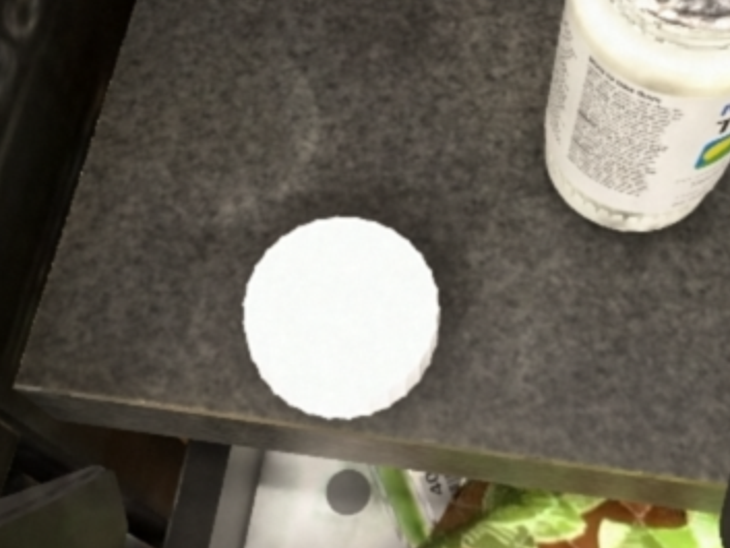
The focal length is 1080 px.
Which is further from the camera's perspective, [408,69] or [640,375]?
[408,69]

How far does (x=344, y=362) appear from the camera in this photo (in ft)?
0.91

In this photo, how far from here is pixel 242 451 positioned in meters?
0.38

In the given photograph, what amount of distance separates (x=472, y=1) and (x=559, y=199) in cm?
7.3

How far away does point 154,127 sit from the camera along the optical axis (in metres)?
0.32

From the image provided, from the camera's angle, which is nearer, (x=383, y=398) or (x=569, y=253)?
(x=383, y=398)

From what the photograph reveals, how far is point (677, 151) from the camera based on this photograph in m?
0.25

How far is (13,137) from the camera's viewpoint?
29.5cm

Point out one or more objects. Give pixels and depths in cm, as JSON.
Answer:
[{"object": "white pill bottle", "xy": [681, 7], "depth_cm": 20.9}, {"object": "white bottle cap", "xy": [342, 329], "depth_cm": 28.0}]

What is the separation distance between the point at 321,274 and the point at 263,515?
0.15 meters

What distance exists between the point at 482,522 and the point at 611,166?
14.1 cm

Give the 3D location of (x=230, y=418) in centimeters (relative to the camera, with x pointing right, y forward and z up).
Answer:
(-3.5, 29.3, -3.8)

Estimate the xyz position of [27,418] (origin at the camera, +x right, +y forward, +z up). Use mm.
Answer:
(-101, 338, -43)

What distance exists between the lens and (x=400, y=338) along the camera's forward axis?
27.9 centimetres

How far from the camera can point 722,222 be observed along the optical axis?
0.30m

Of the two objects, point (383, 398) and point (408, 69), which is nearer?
point (383, 398)

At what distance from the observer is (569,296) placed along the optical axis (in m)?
0.30

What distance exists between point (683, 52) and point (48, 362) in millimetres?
186
